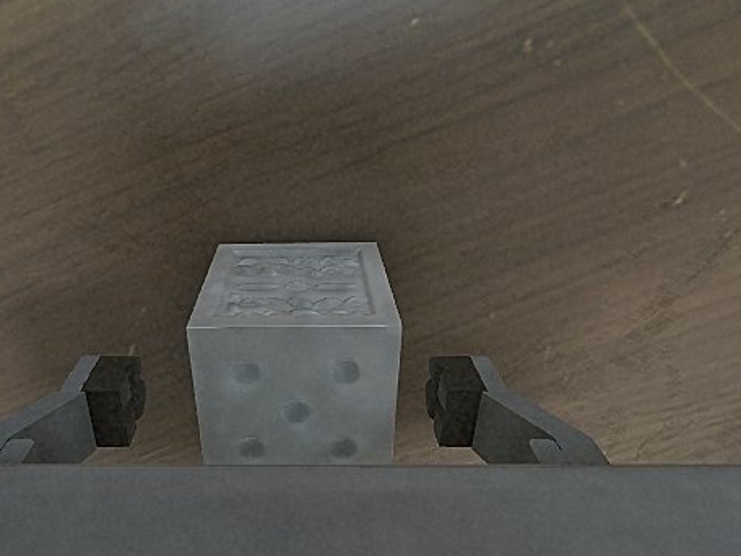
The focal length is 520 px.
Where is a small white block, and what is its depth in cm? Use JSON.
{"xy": [311, 308], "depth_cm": 13.8}
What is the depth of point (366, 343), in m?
0.129
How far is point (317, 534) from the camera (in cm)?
7.9
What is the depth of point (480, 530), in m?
0.080
